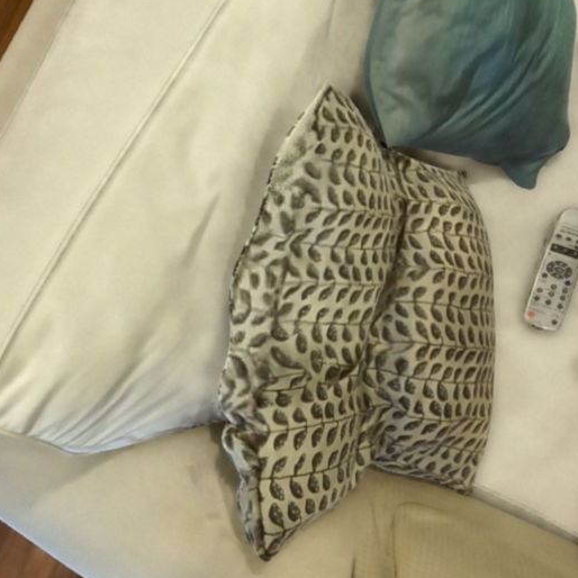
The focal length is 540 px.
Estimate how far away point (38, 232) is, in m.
0.425
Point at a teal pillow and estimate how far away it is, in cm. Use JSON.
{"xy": [481, 53], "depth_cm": 62.3}
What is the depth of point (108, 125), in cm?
45.6
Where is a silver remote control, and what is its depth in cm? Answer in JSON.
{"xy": [566, 237], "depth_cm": 70.3}
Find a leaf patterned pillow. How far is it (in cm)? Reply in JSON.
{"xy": [385, 234], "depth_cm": 59.5}
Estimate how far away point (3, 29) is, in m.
1.600
